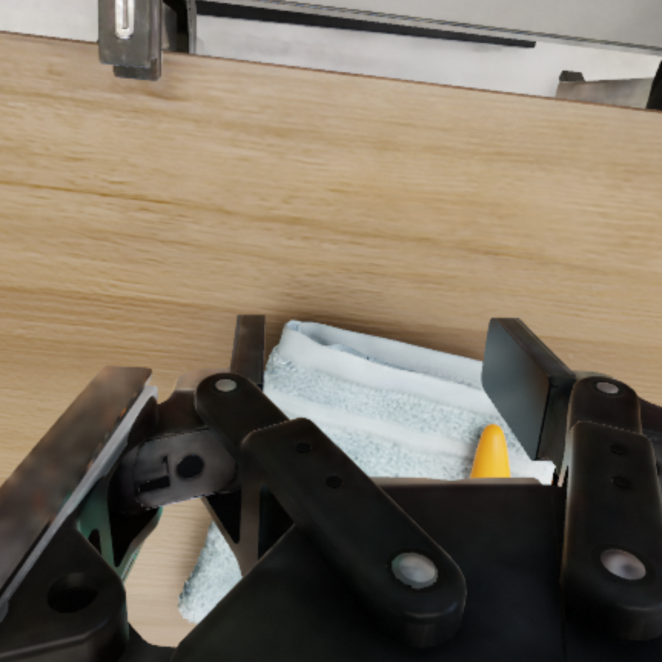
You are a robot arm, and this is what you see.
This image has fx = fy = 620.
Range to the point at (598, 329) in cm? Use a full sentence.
From the viewpoint of this photo, the point at (598, 329) is 30.7cm away.
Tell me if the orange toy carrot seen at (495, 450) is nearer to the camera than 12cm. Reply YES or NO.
NO
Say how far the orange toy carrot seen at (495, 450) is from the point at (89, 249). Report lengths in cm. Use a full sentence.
The orange toy carrot seen at (495, 450) and the point at (89, 249) sit about 20.5cm from each other.
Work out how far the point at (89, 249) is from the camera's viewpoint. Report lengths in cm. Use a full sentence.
From the viewpoint of this photo, the point at (89, 249) is 26.6cm away.
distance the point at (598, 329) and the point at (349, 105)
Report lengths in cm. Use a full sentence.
The actual distance between the point at (598, 329) and the point at (349, 105) is close to 16.2cm.
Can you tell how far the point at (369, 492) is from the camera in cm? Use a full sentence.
Relative to the camera, the point at (369, 492) sits at a depth of 8.6cm.
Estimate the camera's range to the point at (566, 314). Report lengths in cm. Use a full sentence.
From the viewpoint of this photo, the point at (566, 314) is 30.2cm away.
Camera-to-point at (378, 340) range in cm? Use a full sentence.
The point at (378, 340) appears at a camera distance of 28.8cm.
